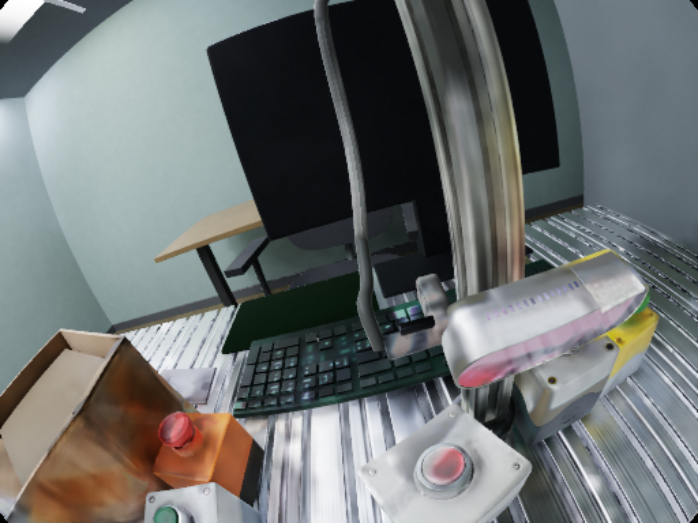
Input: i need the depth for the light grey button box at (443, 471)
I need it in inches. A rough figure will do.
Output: 4
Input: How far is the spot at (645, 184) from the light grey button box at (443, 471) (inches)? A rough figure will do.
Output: 26
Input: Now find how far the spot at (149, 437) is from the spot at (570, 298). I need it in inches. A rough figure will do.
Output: 12
